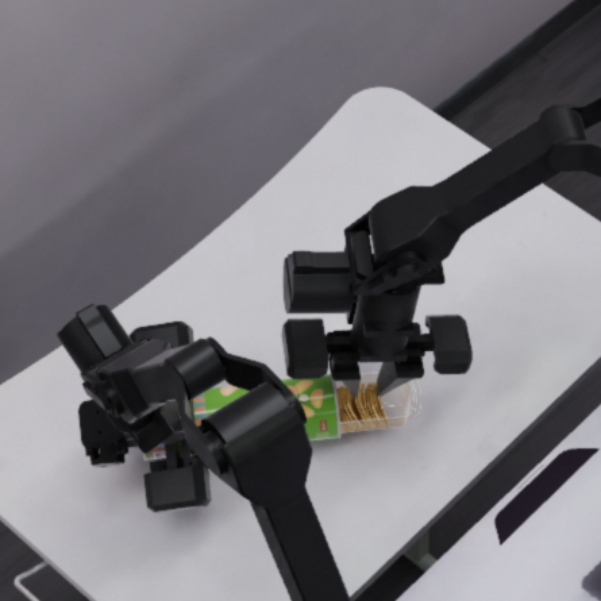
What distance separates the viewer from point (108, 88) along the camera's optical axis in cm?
237.0

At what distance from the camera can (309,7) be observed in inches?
102.12

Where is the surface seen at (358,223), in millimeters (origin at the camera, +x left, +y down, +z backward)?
(-55, -73, -1728)

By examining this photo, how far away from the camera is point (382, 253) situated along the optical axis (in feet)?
5.47

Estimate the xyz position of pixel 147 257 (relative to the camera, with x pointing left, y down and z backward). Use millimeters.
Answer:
(222, -63, -2663)

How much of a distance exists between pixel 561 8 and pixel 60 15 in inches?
47.04

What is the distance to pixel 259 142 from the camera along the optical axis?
2.70 meters

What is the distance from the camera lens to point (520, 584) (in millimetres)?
1708

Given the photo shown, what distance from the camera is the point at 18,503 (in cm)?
188.9

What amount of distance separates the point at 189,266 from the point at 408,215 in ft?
1.50

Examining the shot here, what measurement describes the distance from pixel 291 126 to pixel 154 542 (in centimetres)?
102.8

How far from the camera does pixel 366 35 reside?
2745 mm

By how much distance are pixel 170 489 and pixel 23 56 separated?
66.8 centimetres

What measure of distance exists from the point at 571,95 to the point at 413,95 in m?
0.32

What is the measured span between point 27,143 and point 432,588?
89.7 cm

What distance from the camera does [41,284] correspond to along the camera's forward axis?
2511 millimetres

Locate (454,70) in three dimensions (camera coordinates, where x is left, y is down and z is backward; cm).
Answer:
(-25.3, -37.7, -300.1)

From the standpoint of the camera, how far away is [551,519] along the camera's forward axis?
1.75m
